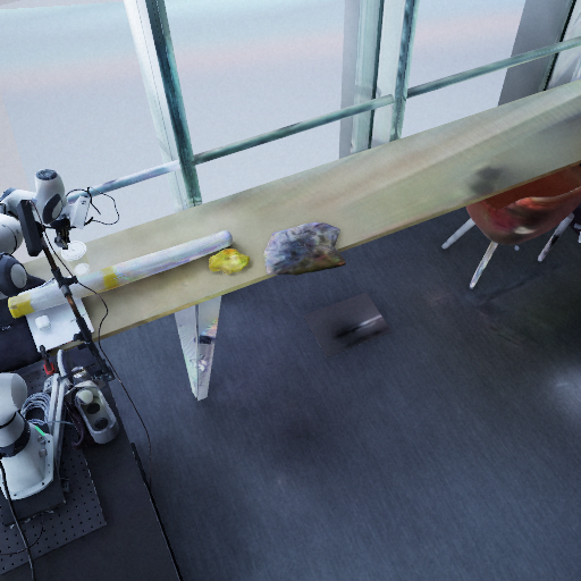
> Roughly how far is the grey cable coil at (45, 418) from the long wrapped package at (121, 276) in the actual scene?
0.59 m
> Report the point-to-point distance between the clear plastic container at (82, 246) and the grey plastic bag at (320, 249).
0.90 m
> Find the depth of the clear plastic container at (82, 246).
2.47 m
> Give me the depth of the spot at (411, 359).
3.09 m
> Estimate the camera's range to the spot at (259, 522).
2.66 m
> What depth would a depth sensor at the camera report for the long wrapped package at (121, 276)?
2.45 m
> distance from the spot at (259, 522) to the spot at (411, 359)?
1.02 m
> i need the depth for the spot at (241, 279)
2.51 m
